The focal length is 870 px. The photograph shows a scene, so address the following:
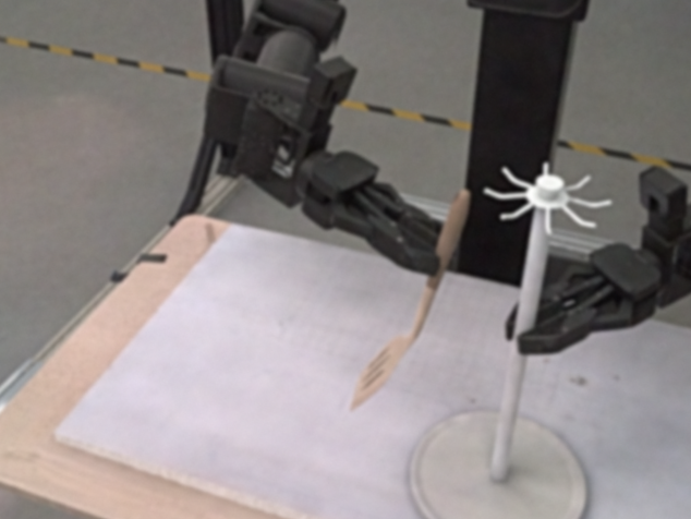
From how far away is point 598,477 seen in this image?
1063 mm

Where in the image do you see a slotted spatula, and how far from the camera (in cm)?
[370,384], 95.7 cm

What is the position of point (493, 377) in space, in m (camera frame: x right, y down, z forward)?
(0.204, 0.163, 1.197)

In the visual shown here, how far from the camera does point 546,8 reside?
4.031 ft

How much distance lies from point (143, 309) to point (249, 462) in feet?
1.206

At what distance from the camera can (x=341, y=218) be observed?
0.867 meters

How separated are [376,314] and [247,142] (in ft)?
1.449

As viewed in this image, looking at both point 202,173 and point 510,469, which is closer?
point 510,469

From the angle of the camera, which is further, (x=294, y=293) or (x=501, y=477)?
(x=294, y=293)

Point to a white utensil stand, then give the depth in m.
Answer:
(514, 504), 1.017 m

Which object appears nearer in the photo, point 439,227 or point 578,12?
point 439,227

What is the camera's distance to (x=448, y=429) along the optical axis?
43.62 inches

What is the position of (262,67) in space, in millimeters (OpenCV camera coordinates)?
(-98, -227, 1019)

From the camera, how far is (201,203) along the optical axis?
2.598 meters

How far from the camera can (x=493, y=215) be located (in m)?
1.647

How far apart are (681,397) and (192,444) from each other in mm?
654

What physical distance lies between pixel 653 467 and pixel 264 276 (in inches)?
25.02

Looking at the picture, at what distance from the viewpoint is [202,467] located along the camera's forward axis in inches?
42.28

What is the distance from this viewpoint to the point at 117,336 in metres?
1.290
